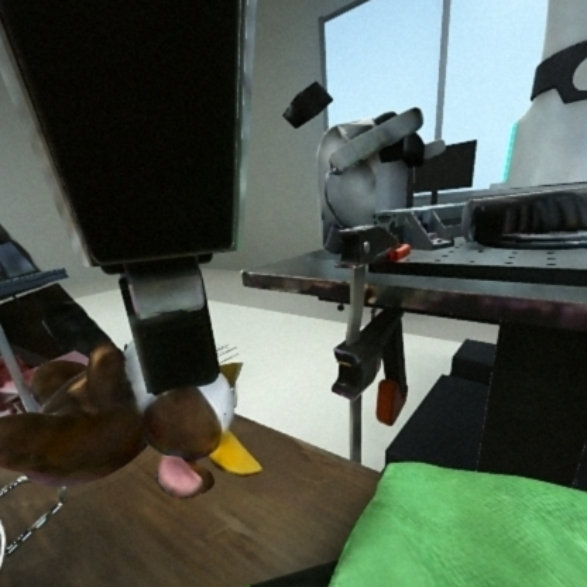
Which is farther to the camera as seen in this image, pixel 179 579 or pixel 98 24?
pixel 179 579

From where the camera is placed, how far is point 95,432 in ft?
0.266

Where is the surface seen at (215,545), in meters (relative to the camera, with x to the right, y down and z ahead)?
(-0.031, 0.105, 0.116)

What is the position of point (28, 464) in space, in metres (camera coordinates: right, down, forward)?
(-0.064, 0.043, 0.073)

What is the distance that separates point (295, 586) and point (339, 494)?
6.4cm

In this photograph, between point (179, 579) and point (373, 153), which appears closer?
point (179, 579)

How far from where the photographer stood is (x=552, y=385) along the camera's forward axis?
247 millimetres

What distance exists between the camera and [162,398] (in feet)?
0.298

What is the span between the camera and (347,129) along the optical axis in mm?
363

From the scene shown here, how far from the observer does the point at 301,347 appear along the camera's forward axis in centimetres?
198.9

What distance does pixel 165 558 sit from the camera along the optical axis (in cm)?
11.3

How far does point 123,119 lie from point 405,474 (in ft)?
0.478

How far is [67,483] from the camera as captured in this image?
8.2 centimetres

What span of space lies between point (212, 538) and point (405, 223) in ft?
1.044

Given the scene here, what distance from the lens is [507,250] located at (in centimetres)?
28.3

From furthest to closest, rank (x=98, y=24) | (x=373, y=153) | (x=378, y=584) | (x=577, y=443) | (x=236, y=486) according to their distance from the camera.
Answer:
(x=373, y=153) > (x=577, y=443) > (x=236, y=486) > (x=378, y=584) > (x=98, y=24)

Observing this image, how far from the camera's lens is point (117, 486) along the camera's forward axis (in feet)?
0.493

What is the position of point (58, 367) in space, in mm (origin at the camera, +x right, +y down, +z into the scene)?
(-78, 26, 103)

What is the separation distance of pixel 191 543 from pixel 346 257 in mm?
192

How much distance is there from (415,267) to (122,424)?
0.242 metres

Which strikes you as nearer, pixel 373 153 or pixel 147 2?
pixel 147 2

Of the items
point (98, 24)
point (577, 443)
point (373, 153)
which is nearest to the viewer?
point (98, 24)

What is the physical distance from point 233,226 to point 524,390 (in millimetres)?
311
